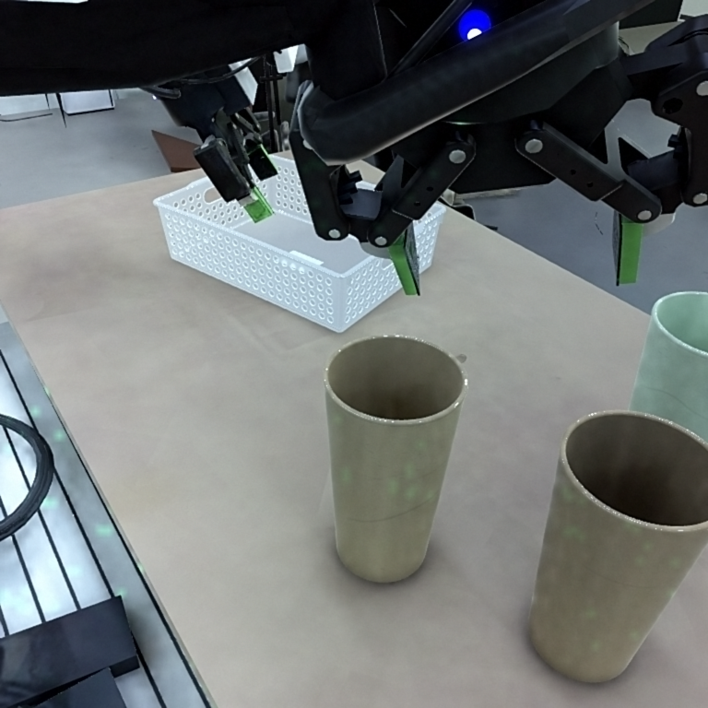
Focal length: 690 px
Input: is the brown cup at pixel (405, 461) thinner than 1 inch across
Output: No
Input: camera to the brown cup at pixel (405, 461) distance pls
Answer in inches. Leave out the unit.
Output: 15.8
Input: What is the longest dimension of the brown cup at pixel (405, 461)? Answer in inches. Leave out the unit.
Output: 6.7
